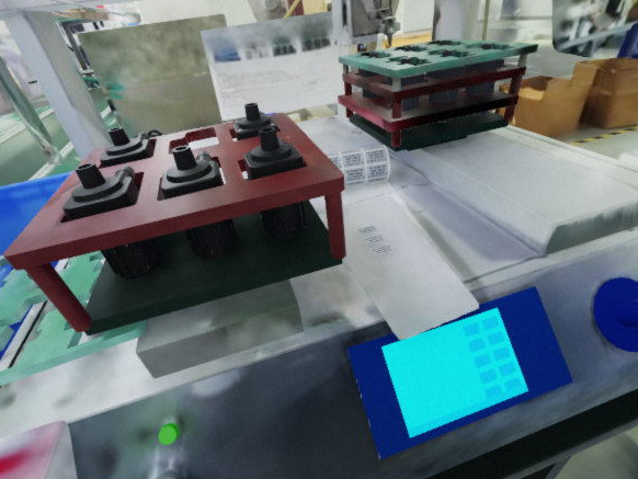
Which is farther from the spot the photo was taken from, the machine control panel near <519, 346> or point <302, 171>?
machine control panel near <519, 346>
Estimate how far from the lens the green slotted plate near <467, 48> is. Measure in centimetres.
44.2
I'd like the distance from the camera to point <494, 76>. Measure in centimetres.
41.9
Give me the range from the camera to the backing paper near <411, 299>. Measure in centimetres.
28.5
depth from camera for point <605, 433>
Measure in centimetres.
32.1
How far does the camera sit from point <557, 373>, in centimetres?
28.3
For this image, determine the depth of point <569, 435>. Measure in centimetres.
32.1
